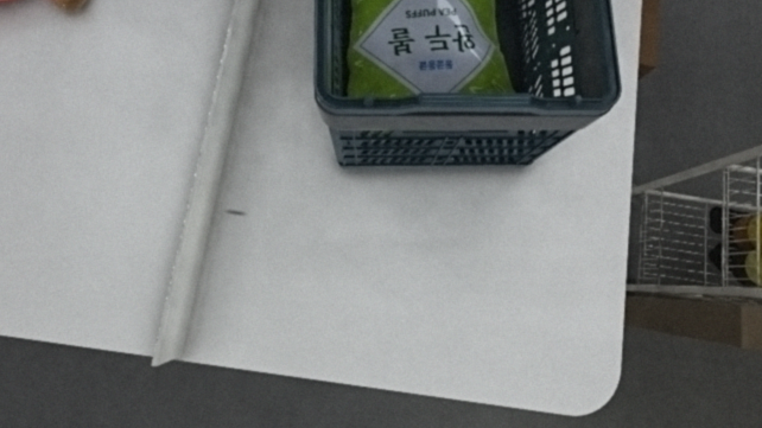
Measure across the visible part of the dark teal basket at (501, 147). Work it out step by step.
Real size ~ 20.5 cm
Opposite edges: (314, 13), (612, 13)
Size in pixels = 612 - 314 = 298 px
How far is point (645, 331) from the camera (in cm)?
118.1
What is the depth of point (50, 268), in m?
0.402
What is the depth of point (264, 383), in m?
1.085
